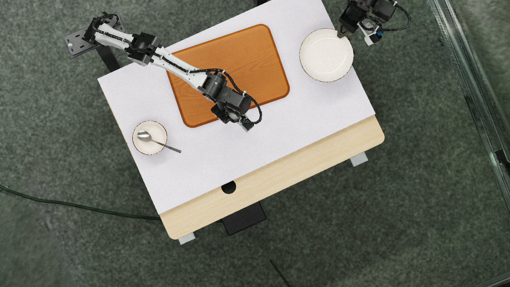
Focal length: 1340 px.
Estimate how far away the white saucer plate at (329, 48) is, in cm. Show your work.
Real span ≈ 17.9 cm
Edge pixels: (326, 28), (326, 82)
Span in the image = 82 - 28 = 54 px
Distance from the camera = focal length · real span / span in the image = 1340 · 17.9 / 54 = 444.2 cm
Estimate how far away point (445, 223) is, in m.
5.084
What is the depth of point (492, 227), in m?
5.081
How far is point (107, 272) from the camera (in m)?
5.071
